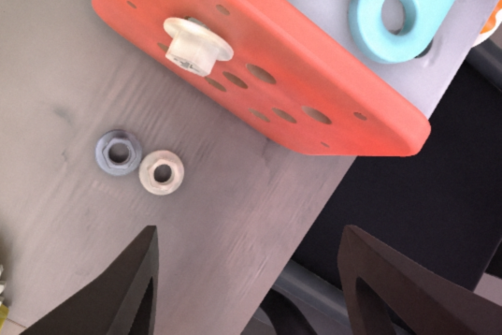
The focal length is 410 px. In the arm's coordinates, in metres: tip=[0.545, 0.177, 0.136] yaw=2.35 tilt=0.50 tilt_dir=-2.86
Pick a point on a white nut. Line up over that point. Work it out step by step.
White nut: at (177, 176)
Going straight down, the gripper lands at: (158, 167)
Offset right in the image ≈ 0.011 m
Offset up in the image ≈ -0.006 m
Image right, in the arm's axes = (cos(yaw), sin(yaw)) = (cos(2.35), sin(2.35)) = (-0.703, 0.711)
Image up, in the arm's axes = (-sin(yaw), cos(yaw)) = (-0.711, -0.703)
Move = offset right × image right + offset up × image up = 0.011 × (-0.703, 0.711) + (-0.006) × (-0.711, -0.703) = (-0.003, 0.012) m
Goal = tip + move = (0.545, 0.177) + (-0.003, 0.012) = (0.542, 0.189) m
Length of the move = √((-0.003)² + 0.012²) = 0.012 m
Lined up before the move (within 0.02 m)? 0.012 < 0.02, so yes
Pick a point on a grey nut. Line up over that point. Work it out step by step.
Grey nut: at (107, 161)
Going straight down, the gripper lands at: (158, 167)
Offset right in the image ≈ -0.037 m
Offset up in the image ≈ 0.007 m
Image right, in the arm's axes = (cos(yaw), sin(yaw)) = (cos(2.35), sin(2.35)) = (-0.703, 0.711)
Image up, in the arm's axes = (-sin(yaw), cos(yaw)) = (-0.711, -0.703)
Move = offset right × image right + offset up × image up = -0.037 × (-0.703, 0.711) + 0.007 × (-0.711, -0.703) = (0.021, -0.031) m
Goal = tip + move = (0.545, 0.177) + (0.021, -0.031) = (0.566, 0.146) m
Length of the move = √(0.021² + (-0.031)²) = 0.037 m
Lined up before the move (within 0.02 m)? 0.037 ≥ 0.02, so no
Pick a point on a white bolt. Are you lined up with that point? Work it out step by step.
White bolt: at (193, 45)
Going straight down, the gripper lands at: (158, 167)
Offset right in the image ≈ -0.003 m
Offset up in the image ≈ 0.066 m
Image right, in the arm's axes = (cos(yaw), sin(yaw)) = (cos(2.35), sin(2.35)) = (-0.703, 0.711)
Image up, in the arm's axes = (-sin(yaw), cos(yaw)) = (-0.711, -0.703)
Move = offset right × image right + offset up × image up = -0.003 × (-0.703, 0.711) + 0.066 × (-0.711, -0.703) = (-0.045, -0.049) m
Goal = tip + move = (0.545, 0.177) + (-0.045, -0.049) = (0.500, 0.128) m
Length of the move = √((-0.045)² + (-0.049)²) = 0.067 m
Lined up (within 0.02 m)? 0.067 ≥ 0.02, so no
